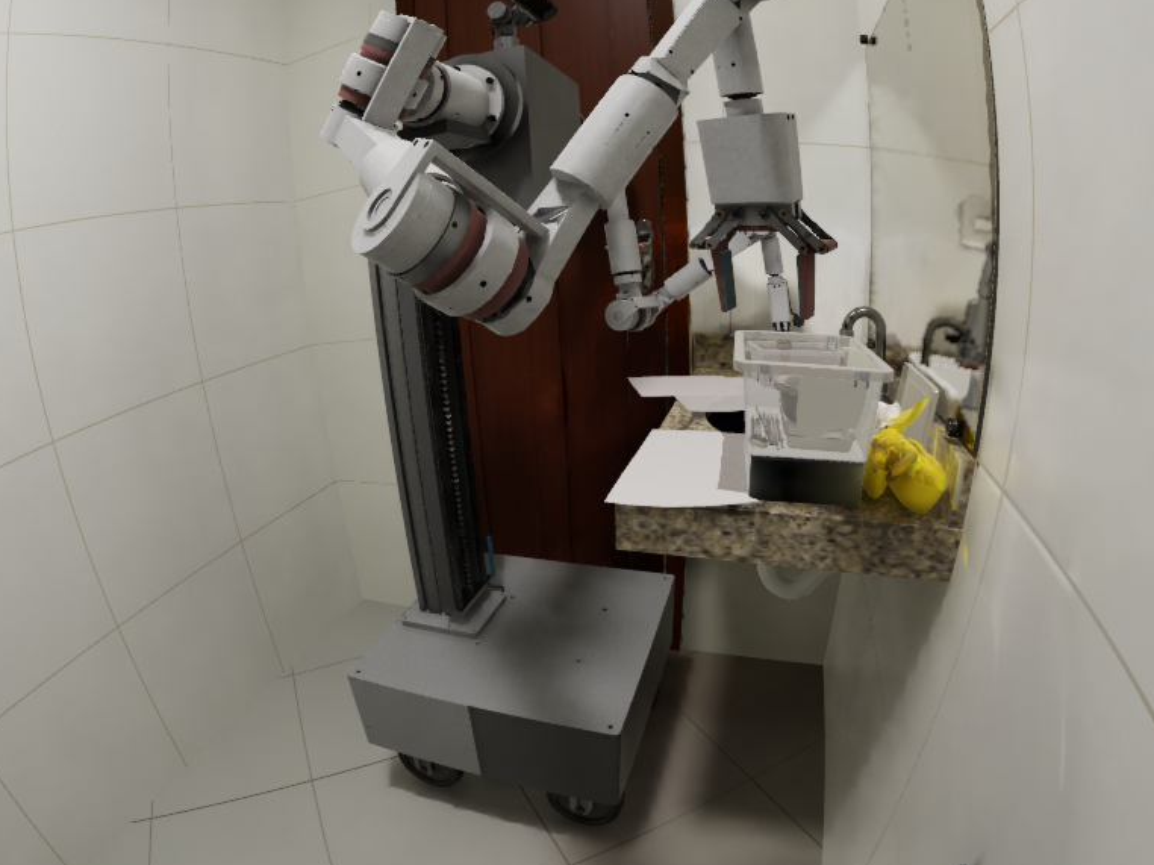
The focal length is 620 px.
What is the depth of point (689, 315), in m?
1.398
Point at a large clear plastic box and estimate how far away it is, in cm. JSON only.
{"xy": [810, 403], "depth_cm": 63.8}
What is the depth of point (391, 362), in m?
1.102
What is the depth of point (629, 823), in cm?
124.8
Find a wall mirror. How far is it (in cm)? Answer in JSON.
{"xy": [930, 135], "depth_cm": 62.6}
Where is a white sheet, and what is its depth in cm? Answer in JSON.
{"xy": [656, 471], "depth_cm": 80.5}
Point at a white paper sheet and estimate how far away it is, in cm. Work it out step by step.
Pixel: (676, 384)
Endpoints: (633, 386), (737, 386)
Span in pixels = 737 - 633 = 104 px
Actual span ~ 22.3 cm
Distance from the camera = focal length * actual span / span in pixels = 620 * 22.3 / 104 = 132.9 cm
